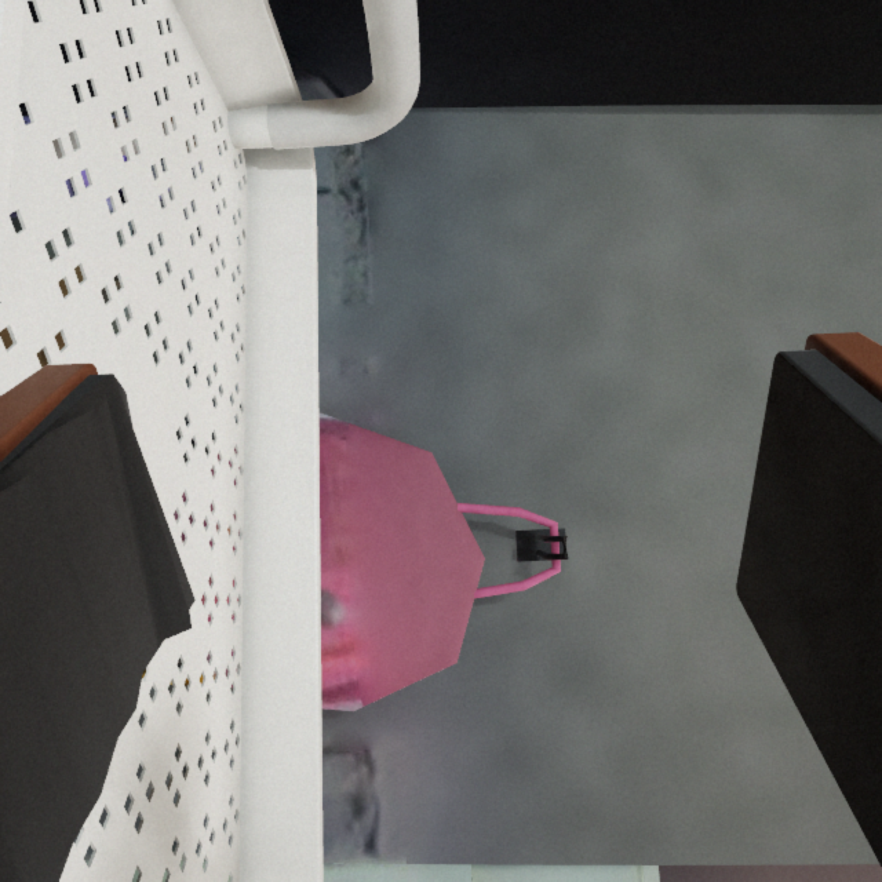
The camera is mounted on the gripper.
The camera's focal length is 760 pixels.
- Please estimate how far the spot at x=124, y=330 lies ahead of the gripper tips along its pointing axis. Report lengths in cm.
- 15 cm
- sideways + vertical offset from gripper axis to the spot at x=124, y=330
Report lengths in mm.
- left 96 mm / down 38 mm
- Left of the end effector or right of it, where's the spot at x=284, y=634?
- left
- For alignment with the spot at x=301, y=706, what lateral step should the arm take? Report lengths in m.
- left 0.06 m
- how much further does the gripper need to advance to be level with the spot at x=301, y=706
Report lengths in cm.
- 17 cm
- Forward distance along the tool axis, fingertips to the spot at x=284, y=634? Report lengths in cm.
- 19 cm
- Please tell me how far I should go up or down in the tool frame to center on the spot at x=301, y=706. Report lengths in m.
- down 0.21 m
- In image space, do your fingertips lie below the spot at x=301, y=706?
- no
